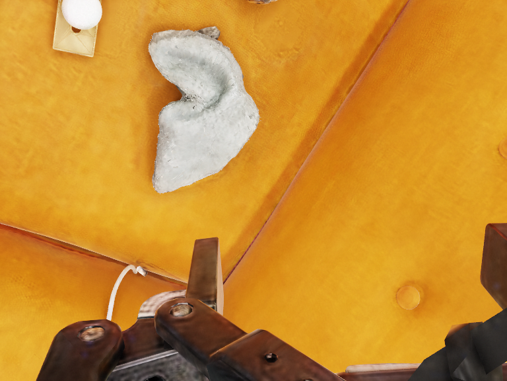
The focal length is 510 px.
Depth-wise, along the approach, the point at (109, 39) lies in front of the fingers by 41.4 cm.
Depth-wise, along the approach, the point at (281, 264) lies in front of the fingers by 36.6 cm.
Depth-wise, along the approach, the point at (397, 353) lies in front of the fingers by 24.4 cm.
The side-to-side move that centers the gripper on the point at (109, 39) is 16.7 cm to the left.
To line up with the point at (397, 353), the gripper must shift right.
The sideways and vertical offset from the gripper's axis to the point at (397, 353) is 11.4 cm to the right and 23.0 cm down.
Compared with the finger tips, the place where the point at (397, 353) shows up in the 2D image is lower.
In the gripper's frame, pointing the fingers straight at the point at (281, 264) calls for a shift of 1.5 cm to the right and 19.9 cm down.
